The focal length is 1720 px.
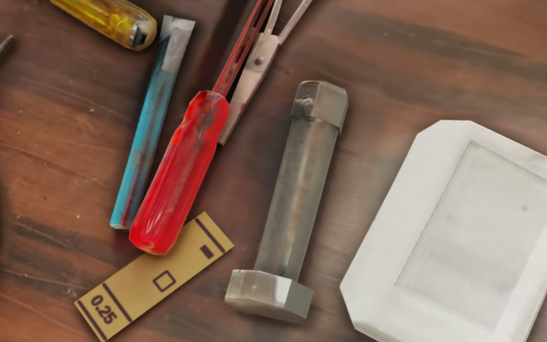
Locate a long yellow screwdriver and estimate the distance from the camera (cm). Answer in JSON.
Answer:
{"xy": [117, 20], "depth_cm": 108.2}

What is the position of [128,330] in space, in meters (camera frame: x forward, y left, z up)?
(1.050, 0.089, -0.098)

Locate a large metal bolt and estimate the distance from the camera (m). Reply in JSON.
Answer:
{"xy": [284, 225], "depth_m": 1.020}

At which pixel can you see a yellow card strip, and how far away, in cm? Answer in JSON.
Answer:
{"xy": [105, 300], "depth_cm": 105.3}

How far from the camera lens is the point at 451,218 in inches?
40.40

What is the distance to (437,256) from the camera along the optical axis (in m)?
1.021

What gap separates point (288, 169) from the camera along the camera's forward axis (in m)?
1.032

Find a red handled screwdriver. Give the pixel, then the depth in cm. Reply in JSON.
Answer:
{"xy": [148, 234], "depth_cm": 103.6}

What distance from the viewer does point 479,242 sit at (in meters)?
1.020

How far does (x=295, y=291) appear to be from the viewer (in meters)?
1.004

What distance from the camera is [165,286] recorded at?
1.052 metres

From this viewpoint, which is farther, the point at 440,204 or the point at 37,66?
the point at 37,66

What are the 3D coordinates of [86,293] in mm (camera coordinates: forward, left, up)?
(1060, 115, -76)

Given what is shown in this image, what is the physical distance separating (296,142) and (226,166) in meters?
0.057

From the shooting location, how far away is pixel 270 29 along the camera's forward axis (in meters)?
1.086

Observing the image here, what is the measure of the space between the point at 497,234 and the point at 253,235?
0.150 meters

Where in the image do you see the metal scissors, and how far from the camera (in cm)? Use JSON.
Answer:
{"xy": [240, 97], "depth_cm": 107.5}

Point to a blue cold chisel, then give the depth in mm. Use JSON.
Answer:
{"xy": [158, 93], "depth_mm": 1075}

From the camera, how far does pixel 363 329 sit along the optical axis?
1.016m

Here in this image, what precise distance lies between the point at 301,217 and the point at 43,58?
0.211 m

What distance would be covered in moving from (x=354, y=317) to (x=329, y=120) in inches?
4.75
